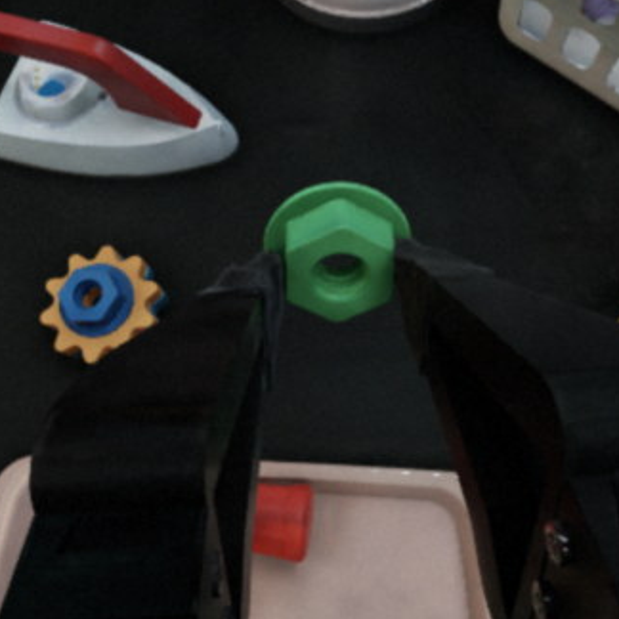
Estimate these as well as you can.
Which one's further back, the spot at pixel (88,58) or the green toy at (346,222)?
spot at pixel (88,58)
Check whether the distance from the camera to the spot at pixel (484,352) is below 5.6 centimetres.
No
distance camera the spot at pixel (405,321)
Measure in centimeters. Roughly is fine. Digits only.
14
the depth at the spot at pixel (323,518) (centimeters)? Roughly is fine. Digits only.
29
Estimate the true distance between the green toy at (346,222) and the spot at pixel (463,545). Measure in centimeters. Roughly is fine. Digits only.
19
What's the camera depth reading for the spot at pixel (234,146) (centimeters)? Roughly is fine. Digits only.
33
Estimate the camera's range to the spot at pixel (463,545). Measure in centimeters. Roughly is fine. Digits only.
28
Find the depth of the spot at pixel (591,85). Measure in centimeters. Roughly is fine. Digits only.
31
